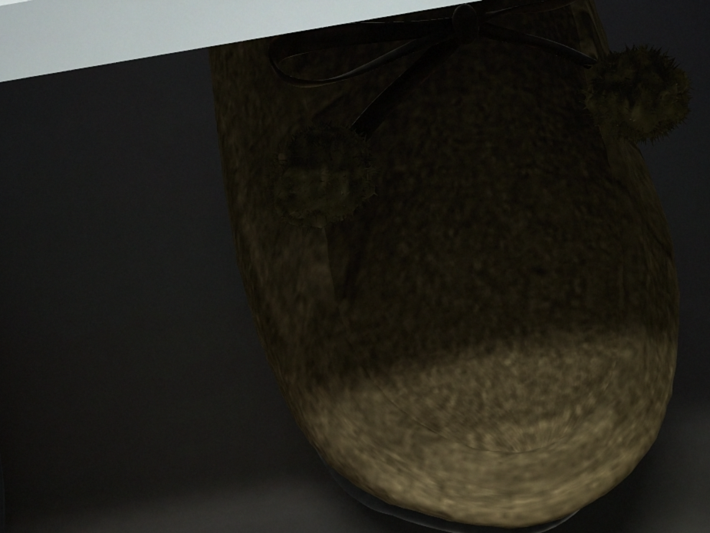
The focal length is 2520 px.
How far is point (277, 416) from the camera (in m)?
0.53
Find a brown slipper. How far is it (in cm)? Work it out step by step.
Position in the image: (524, 279)
Edges: (247, 300), (673, 247)
Size in pixels = √((673 − 247)² + (300 − 247)²) = 429 px
True size ≈ 8.5 cm
Distance = focal length × true size ÷ size in pixels = 2520 × 8.5 ÷ 429 = 49.9 cm
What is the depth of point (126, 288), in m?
0.56
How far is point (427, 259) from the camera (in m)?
0.48
